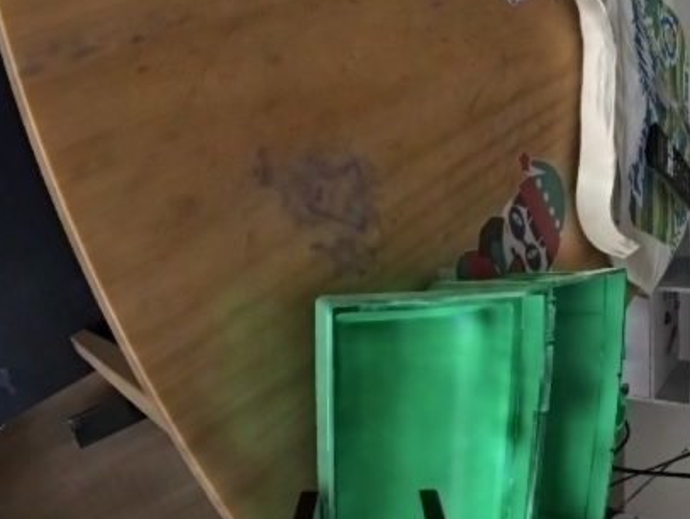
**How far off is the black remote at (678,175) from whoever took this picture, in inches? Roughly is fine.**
Estimated at 16in.

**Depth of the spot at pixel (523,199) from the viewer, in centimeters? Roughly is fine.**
Looks like 28cm.

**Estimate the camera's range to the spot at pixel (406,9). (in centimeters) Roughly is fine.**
The spot at pixel (406,9) sits about 22cm away.

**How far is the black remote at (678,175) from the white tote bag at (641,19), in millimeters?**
Roughly 142mm.

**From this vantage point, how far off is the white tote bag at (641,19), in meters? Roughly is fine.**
0.40m from the camera.

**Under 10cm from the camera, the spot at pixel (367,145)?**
Nope.

